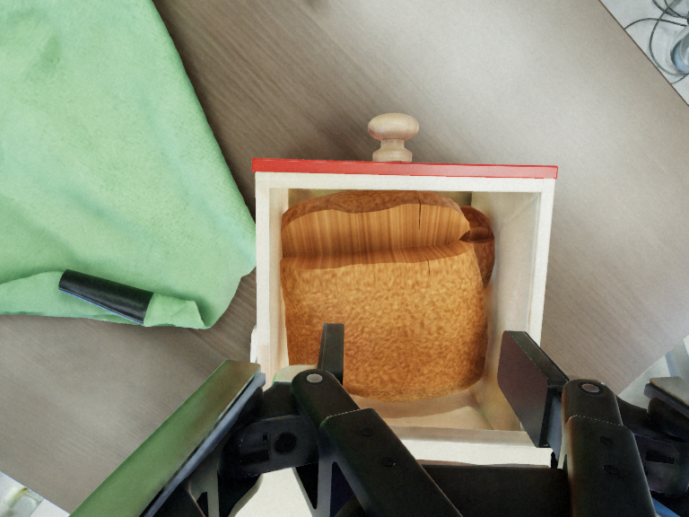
depth at the spot at <263, 190>:
0.17 m
Euclidean the spot at <213, 490>–the spot at <263, 190>:
0.11 m
the spot at <452, 363> z-depth:
0.22 m
